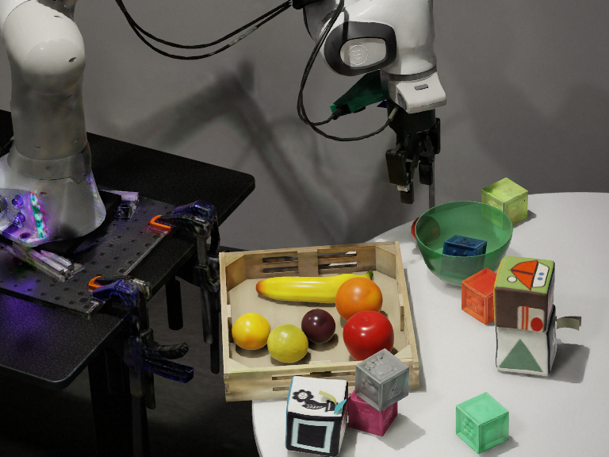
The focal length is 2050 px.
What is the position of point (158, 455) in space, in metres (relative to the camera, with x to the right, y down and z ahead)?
(-0.285, 0.442, 3.998)

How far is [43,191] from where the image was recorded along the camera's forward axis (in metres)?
3.13

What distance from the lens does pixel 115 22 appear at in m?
4.30

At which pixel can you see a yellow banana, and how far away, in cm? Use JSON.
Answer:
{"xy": [298, 285], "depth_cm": 314.0}

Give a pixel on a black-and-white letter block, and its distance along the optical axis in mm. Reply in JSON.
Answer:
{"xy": [328, 401], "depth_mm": 2847}

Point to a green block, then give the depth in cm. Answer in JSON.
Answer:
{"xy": [488, 430], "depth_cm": 285.5}

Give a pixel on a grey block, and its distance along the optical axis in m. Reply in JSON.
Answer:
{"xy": [371, 383], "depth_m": 2.855}

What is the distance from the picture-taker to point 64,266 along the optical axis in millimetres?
3131

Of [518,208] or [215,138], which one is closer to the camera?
[518,208]

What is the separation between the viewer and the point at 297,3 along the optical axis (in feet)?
10.29

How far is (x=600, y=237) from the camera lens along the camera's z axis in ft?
10.75

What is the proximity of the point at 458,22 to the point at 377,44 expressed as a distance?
1008 mm

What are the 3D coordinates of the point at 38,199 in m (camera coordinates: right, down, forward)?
(-0.406, -0.044, 3.129)

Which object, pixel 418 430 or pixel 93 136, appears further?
pixel 93 136

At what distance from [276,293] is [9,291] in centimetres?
40.6

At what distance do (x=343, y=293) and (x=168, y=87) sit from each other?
4.520ft

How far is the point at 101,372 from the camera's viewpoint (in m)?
3.33

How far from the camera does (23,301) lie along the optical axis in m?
3.11

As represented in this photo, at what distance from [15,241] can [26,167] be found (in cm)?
12.5

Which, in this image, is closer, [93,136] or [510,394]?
[510,394]

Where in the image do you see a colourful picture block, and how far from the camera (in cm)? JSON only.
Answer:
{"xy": [531, 285], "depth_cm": 292.0}

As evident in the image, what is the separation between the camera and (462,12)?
4017 mm
